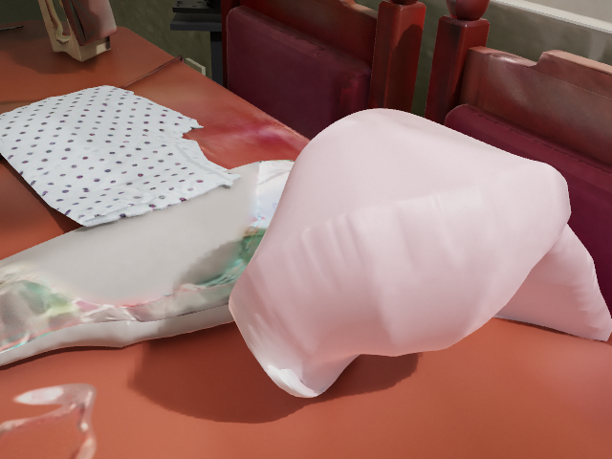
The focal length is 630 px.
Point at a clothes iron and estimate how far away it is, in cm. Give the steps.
Position in the image: (86, 43)
Edges: (47, 30), (117, 30)
Size in pixels = 117 - 47 = 70 px
True size ~ 11.8 cm
Distance from the camera = focal length * true size / size in pixels = 630 * 11.8 / 70 = 106.2 cm
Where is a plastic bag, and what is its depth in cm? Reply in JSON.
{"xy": [330, 267], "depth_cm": 34.0}
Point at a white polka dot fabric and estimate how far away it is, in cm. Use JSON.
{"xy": [120, 165], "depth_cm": 71.9}
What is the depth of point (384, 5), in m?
0.700
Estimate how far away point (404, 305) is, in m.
0.358
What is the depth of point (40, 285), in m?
0.502
